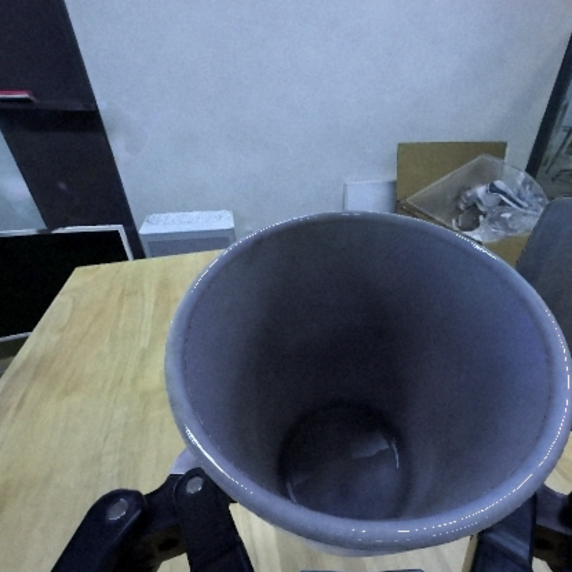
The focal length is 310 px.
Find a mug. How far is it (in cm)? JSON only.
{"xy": [386, 376], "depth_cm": 14.7}
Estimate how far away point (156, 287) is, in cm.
48.2
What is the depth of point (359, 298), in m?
0.118
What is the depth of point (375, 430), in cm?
16.4
